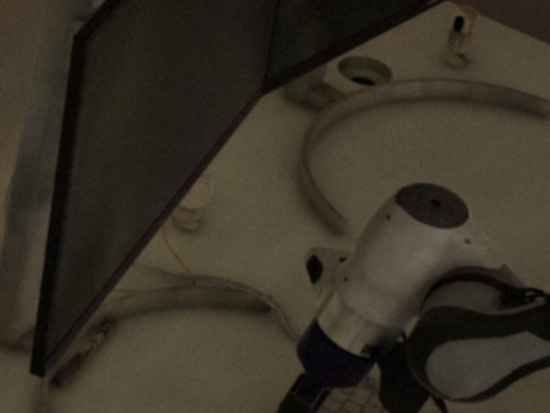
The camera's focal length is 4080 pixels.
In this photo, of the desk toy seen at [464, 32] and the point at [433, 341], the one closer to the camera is the point at [433, 341].
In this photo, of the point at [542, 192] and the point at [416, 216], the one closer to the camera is the point at [416, 216].
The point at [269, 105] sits 4.66 meters from the camera.
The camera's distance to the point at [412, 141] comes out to 4.65 meters.
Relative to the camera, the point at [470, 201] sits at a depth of 4.57 meters.
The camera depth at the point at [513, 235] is 4.53 meters.
